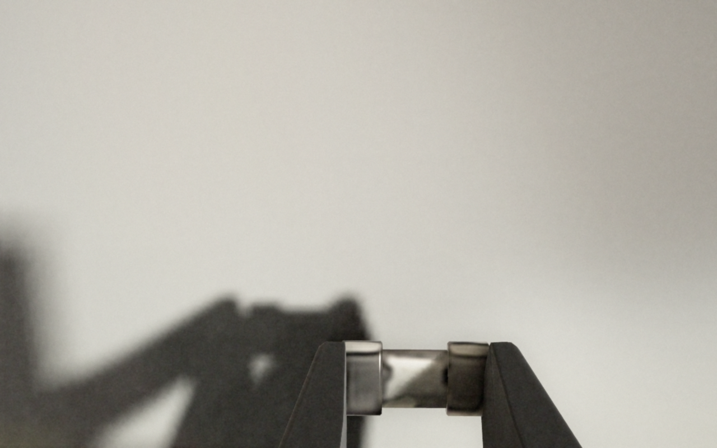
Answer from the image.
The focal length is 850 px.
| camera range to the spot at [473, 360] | 117 mm. |
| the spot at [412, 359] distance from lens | 117 mm. |
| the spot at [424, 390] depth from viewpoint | 118 mm. |
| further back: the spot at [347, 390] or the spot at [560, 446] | The spot at [347, 390]. |
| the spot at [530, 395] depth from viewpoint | 99 mm. |
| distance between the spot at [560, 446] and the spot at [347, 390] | 35 mm. |
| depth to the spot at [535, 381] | 102 mm. |
